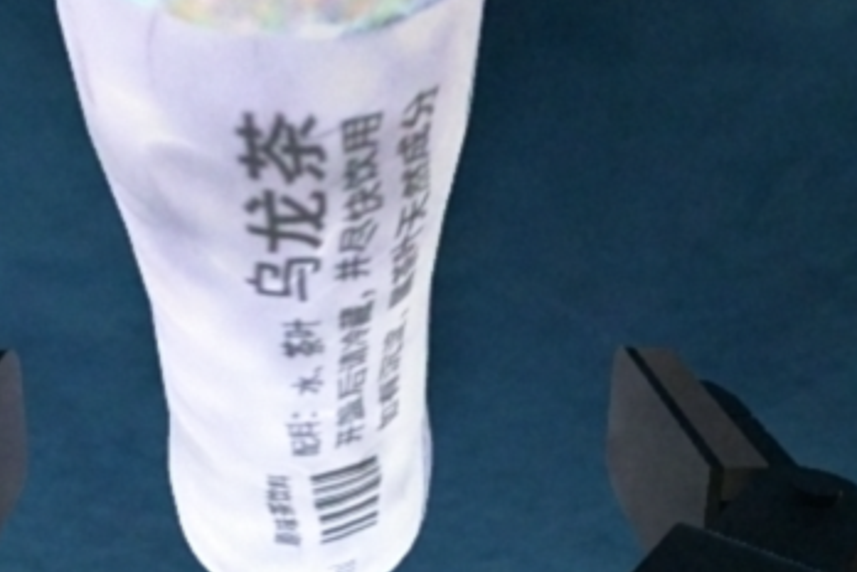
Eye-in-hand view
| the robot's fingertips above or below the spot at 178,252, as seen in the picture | below |
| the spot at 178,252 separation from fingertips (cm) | 3 |
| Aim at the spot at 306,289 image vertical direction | up |
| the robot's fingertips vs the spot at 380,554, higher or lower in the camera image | higher |
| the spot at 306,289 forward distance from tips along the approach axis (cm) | 1 |
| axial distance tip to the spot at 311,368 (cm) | 2 |
